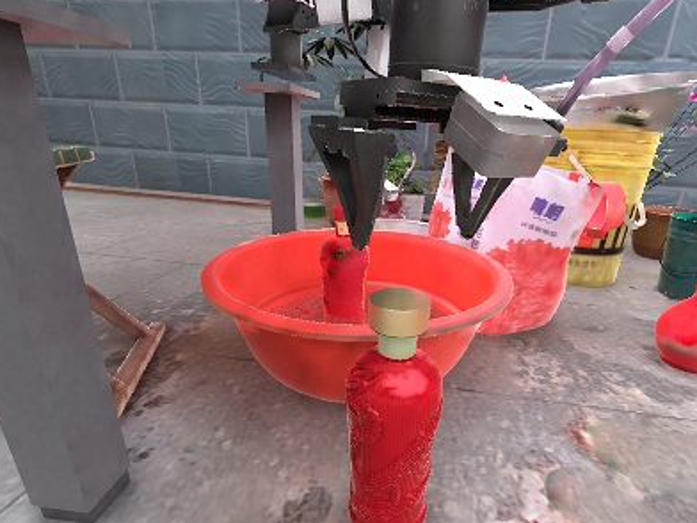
Query: How far is the large steel basin seen at (x=651, y=105) from where the picture was taken? No need to be exact.
Result: 82 cm
Query: How far is the point at (x=0, y=342) from where the picture was taken? No need to be exact.
Result: 33 cm
Query: How far is the point at (x=310, y=292) from where the picture was taken? No need to be exact.
Result: 80 cm
Query: How far is the point at (x=591, y=294) from where the picture was taken? No need to be exact.
Result: 93 cm
Query: How far is the point at (x=267, y=111) from where the picture was taken? No need to be exact.
Result: 86 cm
Query: How far is the point at (x=632, y=155) from where the picture was taken? No need to be exact.
Result: 87 cm
